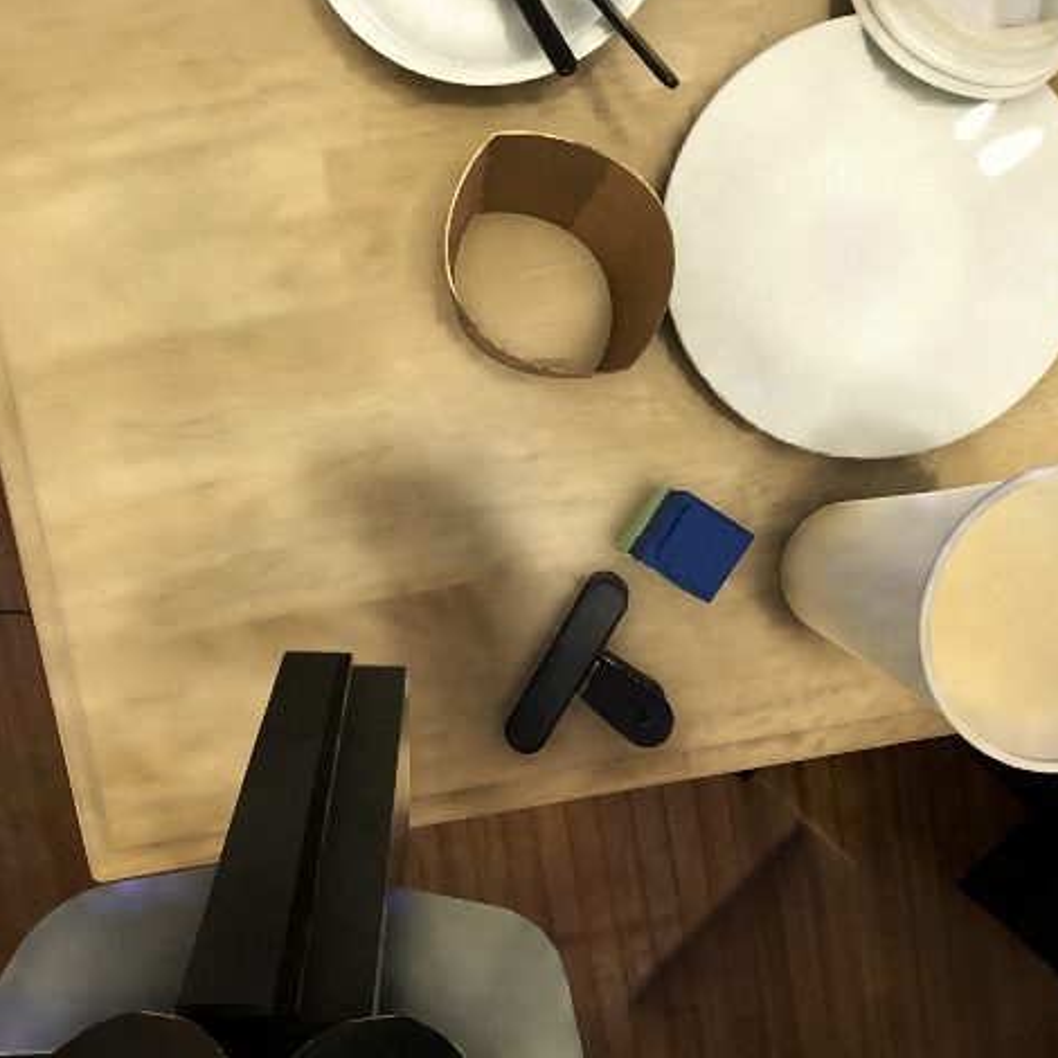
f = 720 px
width of the brown coffee sleeve seen at <635, 273>? Use inches. No need to be exact. Reply in plain English. -> I'd put it at 3 inches.
